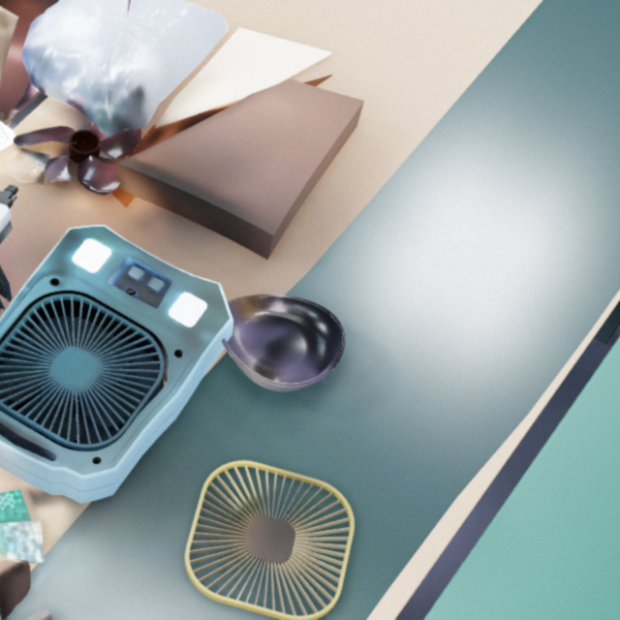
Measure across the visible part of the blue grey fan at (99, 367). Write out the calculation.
Physical size ≈ 20.6 cm
Edges: (9, 305), (175, 420)
Size in pixels = √((175 − 9)² + (420 − 305)²) = 202 px
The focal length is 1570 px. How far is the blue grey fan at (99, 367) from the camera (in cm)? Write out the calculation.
Depth = focal length × physical size ÷ size in pixels = 1570 × 20.6 ÷ 202 = 160.1 cm
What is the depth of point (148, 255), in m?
1.650
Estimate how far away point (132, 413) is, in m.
1.576
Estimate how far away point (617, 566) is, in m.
1.546
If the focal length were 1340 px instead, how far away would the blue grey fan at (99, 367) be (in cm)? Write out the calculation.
Depth = focal length × physical size ÷ size in pixels = 1340 × 20.6 ÷ 202 = 136.7 cm
